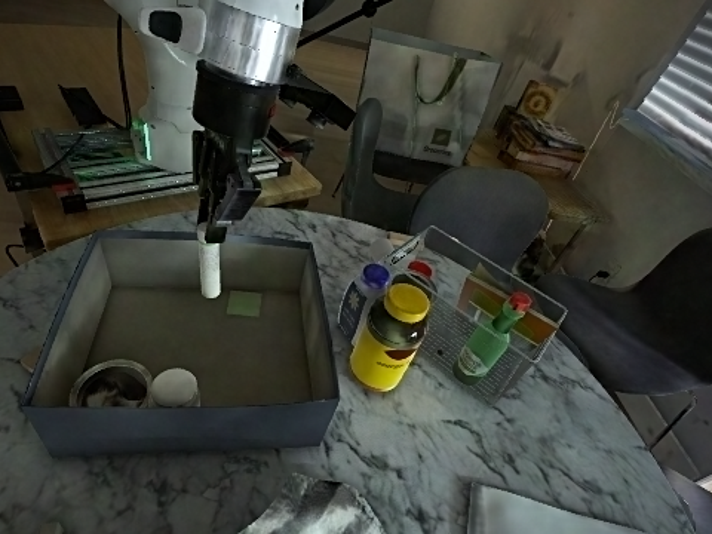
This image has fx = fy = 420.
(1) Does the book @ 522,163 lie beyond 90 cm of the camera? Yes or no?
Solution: Yes.
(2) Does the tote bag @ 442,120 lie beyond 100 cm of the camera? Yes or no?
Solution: Yes.
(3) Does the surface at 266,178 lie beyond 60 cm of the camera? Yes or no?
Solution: Yes.
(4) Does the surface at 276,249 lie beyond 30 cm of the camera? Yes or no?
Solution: Yes.
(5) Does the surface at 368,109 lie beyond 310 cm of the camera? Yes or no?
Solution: No.
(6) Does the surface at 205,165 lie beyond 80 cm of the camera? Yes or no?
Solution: No.
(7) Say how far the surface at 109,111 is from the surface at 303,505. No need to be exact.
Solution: 109 cm.
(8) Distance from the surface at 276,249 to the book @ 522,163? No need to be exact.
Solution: 171 cm.
